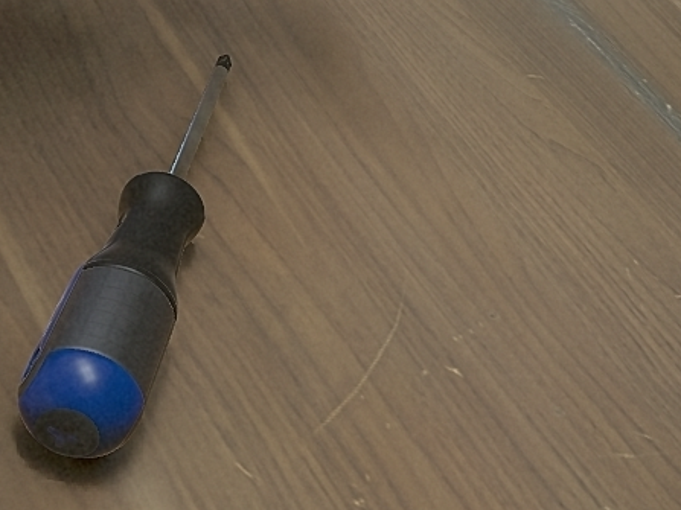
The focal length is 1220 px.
<question>The screwdriver at column 87, row 398 — depth?
(1) 50.2 centimetres (2) 31.8 centimetres</question>
<answer>(2)</answer>
<question>the depth at pixel column 532, row 137?
(1) 29.9 centimetres (2) 16.3 centimetres (3) 54.8 centimetres (4) 8.8 centimetres</question>
<answer>(3)</answer>
<question>What's the length of the vector from the screwdriver at column 87, row 398 to pixel column 198, row 101?
(1) 34.5 centimetres (2) 18.9 centimetres</question>
<answer>(2)</answer>
<question>Camera-to-pixel column 70, row 14 range?
(1) 49.0 centimetres (2) 145.9 centimetres (3) 28.4 centimetres (4) 84.6 centimetres</question>
<answer>(1)</answer>
<question>farther from camera: pixel column 116, row 306 or pixel column 198, row 101?
(1) pixel column 198, row 101 (2) pixel column 116, row 306</question>
<answer>(1)</answer>
<question>Could you estimate how far pixel column 294, row 407 is from the camera?
(1) 72.1 centimetres (2) 20.5 centimetres (3) 38.4 centimetres</question>
<answer>(3)</answer>
<question>Pixel column 67, row 159 — depth?
(1) 20.9 centimetres (2) 42.9 centimetres (3) 88.2 centimetres (4) 10.2 centimetres</question>
<answer>(2)</answer>
<question>i need the depth for pixel column 37, row 262
(1) 21.1 centimetres (2) 38.9 centimetres (3) 11.5 centimetres</question>
<answer>(2)</answer>
